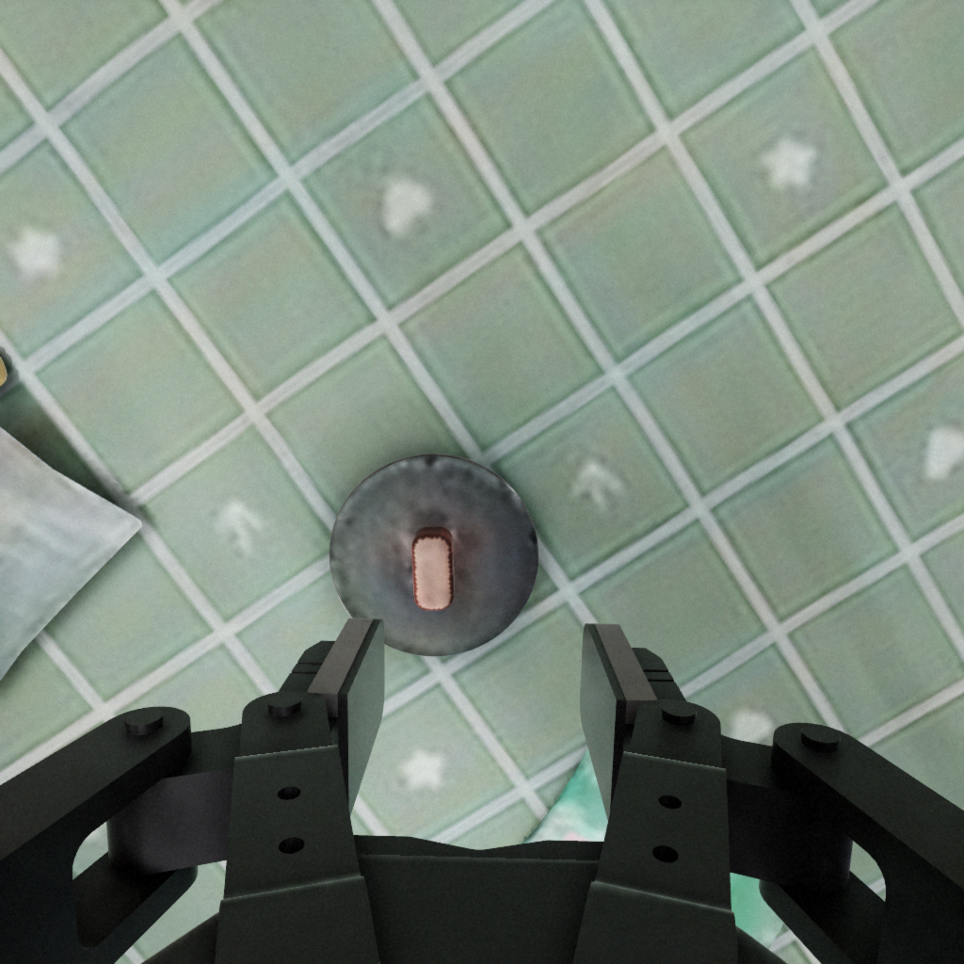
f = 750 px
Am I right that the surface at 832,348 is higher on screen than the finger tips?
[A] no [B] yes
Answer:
B
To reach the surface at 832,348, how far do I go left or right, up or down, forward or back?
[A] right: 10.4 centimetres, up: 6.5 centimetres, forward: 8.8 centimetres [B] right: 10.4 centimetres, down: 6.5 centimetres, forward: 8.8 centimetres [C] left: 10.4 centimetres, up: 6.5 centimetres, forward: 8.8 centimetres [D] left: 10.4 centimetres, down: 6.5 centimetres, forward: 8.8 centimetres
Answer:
A
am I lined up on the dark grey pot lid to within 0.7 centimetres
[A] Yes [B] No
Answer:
B
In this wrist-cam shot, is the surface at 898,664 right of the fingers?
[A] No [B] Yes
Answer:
B
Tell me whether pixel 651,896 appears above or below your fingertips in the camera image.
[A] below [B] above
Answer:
A
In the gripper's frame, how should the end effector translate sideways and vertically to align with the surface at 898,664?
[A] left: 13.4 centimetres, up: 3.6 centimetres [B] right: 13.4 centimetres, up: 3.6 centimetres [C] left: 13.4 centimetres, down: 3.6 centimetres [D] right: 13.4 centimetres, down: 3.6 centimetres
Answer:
D
